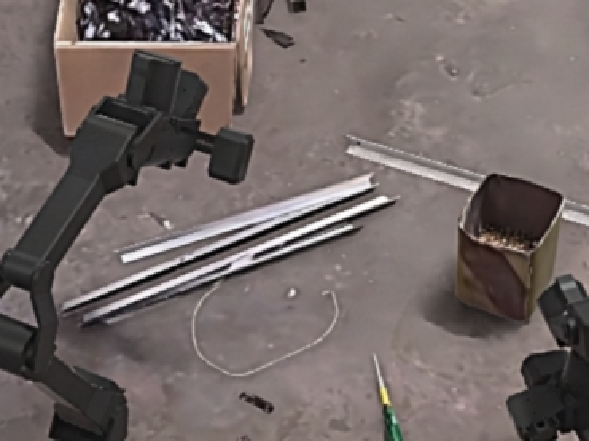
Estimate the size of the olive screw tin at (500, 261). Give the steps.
Physical size: about 18.2 cm
Edges: (484, 310), (527, 181)
Size in the image = sqrt((527 - 484)^2 + (310 - 181)^2) = 136 px
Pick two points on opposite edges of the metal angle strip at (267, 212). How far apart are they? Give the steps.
Physical size: about 38.1 cm
Edges: (121, 257), (369, 181)
Size in the image = sqrt((369 - 121)^2 + (257 - 181)^2) = 259 px
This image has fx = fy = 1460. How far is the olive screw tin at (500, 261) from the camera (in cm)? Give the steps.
Depth = focal length * physical size / size in the image = 1460 * 18.2 / 136 = 195.4 cm
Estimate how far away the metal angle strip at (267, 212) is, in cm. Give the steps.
Depth = focal length * physical size / size in the image = 1460 * 38.1 / 259 = 214.8 cm
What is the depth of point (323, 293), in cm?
203.7
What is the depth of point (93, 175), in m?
1.584
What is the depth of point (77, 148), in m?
1.602
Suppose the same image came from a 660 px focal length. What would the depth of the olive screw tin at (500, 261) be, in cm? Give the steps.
Depth = focal length * physical size / size in the image = 660 * 18.2 / 136 = 88.3 cm
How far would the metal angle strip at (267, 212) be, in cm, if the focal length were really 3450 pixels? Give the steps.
Depth = focal length * physical size / size in the image = 3450 * 38.1 / 259 = 507.5 cm
